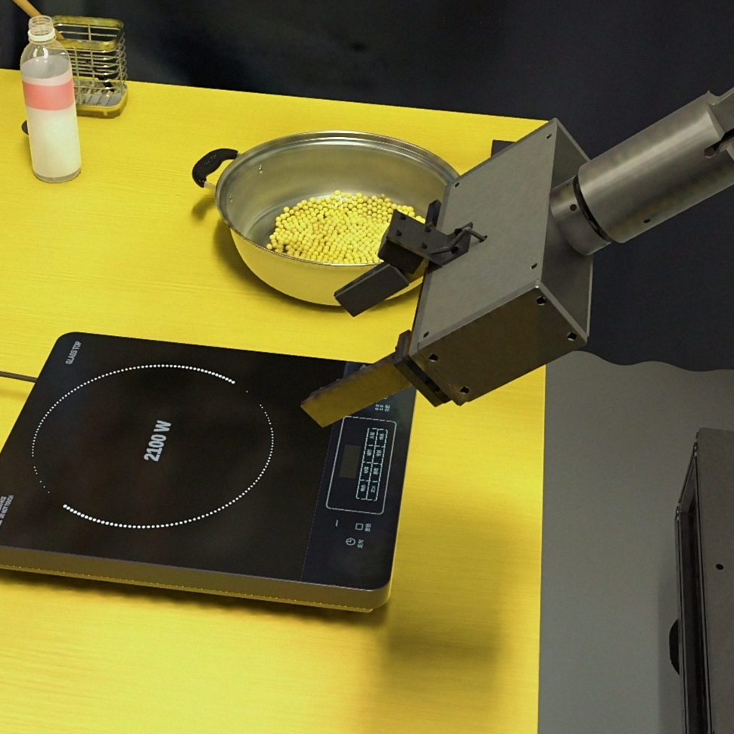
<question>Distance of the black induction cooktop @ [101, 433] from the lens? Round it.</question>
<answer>1.1m.</answer>
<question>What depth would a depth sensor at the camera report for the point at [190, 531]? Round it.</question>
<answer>1.1m.</answer>
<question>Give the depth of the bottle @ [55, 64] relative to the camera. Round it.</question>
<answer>1.5m.</answer>
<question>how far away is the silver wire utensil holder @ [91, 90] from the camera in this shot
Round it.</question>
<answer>1.8m.</answer>
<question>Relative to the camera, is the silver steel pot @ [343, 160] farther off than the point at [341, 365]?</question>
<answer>Yes.</answer>
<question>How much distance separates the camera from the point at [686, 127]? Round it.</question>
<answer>0.6m.</answer>
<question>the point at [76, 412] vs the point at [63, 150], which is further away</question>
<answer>The point at [63, 150].</answer>
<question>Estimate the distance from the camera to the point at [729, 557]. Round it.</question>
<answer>1.6m.</answer>
